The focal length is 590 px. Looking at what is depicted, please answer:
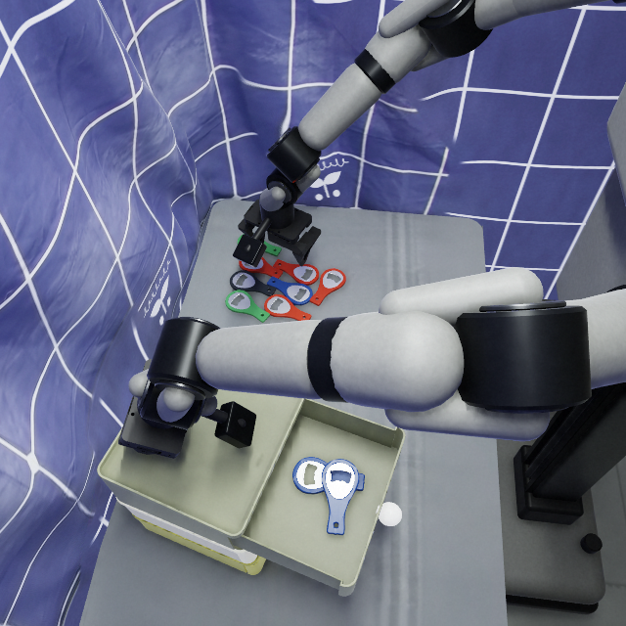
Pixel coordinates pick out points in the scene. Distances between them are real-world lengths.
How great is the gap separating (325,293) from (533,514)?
734mm

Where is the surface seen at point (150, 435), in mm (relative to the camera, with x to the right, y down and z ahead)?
(-178, 134, 645)

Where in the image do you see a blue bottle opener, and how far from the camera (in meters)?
[282, 287], 1.143 meters

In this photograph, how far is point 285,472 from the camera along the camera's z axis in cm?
78.6

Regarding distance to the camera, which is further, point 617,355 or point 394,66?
point 394,66

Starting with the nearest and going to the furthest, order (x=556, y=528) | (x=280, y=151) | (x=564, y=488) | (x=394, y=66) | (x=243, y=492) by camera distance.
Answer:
1. (x=243, y=492)
2. (x=394, y=66)
3. (x=280, y=151)
4. (x=564, y=488)
5. (x=556, y=528)

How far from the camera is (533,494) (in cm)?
135.2

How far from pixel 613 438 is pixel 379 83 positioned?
753 millimetres

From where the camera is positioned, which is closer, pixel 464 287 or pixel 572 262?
pixel 464 287

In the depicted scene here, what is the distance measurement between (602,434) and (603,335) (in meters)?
0.758

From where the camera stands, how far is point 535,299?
391 mm

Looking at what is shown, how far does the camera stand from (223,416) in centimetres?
67.1

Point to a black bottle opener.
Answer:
(262, 288)

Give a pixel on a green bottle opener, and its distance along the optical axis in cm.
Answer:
(244, 307), 111.7 cm

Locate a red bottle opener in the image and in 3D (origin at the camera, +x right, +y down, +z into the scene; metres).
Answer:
[322,290], at (0.018, -0.042, 1.135)

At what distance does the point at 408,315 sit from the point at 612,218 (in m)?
0.463

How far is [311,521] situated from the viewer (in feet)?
2.456

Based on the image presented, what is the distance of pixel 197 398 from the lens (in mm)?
533

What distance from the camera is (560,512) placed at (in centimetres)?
133.9

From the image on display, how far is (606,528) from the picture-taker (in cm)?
159.0

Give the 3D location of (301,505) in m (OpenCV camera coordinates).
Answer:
(-0.014, 0.247, 0.761)
